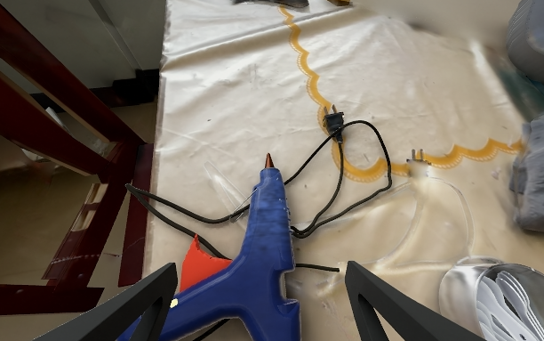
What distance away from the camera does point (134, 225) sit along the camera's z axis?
0.482 meters

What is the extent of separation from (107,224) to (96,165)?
132 millimetres

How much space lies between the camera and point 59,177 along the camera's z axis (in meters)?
1.088

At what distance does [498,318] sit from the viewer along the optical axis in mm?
178

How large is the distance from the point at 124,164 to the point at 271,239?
1.663 ft

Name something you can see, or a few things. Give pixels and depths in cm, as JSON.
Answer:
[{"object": "dark red wooden chair", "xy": [52, 77], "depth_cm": 38.7}, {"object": "blue hot glue gun", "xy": [199, 305], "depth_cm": 16.4}, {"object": "white plastic spoon", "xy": [502, 318], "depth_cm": 17.8}]

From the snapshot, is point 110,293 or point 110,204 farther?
point 110,293

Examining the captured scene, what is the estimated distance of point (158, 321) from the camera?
0.087m

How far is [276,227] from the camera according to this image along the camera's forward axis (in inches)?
7.58

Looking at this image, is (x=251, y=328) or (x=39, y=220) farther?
(x=39, y=220)

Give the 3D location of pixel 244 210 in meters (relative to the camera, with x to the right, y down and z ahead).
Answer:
(-0.031, 0.046, 0.229)

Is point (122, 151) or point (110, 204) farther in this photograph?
point (122, 151)

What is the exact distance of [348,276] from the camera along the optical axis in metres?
0.101

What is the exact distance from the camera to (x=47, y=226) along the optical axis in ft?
3.208

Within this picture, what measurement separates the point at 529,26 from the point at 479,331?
0.469m

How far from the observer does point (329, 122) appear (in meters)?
0.275

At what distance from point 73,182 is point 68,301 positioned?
1034 mm

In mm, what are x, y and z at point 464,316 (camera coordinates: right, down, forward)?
(170, 128, 169)
